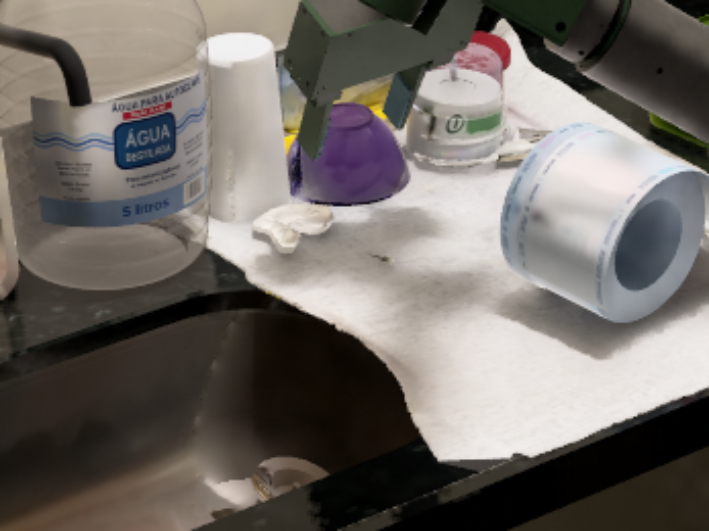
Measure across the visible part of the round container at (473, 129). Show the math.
Physical size ≈ 5.4 cm
Opposite edges: (472, 104), (475, 167)
Apparent size = √((475 − 472)² + (167 − 104)²) = 63 px
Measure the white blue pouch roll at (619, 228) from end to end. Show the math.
Physical size ≈ 16.2 cm
Opposite edges: (512, 178), (692, 263)
Apparent size = √((692 − 512)² + (263 − 178)²) = 199 px
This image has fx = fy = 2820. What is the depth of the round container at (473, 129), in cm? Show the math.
Distance from the camera = focal length × physical size / apparent size = 2820 × 5.4 / 63 = 241.7 cm
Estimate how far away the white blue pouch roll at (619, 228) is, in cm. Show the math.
Distance from the camera = focal length × physical size / apparent size = 2820 × 16.2 / 199 = 229.6 cm
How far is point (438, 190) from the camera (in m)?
2.401
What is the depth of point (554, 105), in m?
2.525
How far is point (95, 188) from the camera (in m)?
2.182
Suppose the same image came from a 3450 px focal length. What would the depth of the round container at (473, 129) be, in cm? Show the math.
Distance from the camera = focal length × physical size / apparent size = 3450 × 5.4 / 63 = 295.7 cm
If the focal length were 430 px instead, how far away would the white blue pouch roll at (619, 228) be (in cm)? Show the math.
Distance from the camera = focal length × physical size / apparent size = 430 × 16.2 / 199 = 35.0 cm
